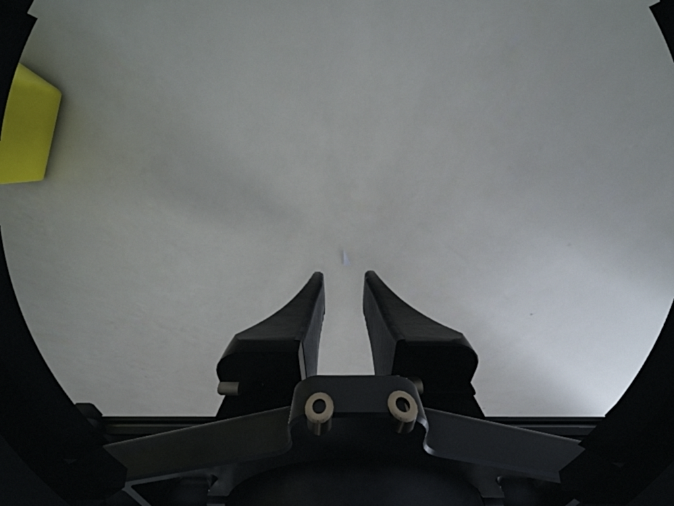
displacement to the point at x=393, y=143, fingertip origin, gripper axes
3.0 centimetres right, 7.8 centimetres up, 3.8 centimetres forward.

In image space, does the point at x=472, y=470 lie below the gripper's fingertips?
Yes.

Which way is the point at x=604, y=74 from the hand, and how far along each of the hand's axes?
14.4 centimetres right, 11.2 centimetres up, 4.1 centimetres forward.

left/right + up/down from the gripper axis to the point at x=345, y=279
0.2 centimetres right, 1.9 centimetres down.

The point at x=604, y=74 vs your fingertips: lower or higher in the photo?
Higher.

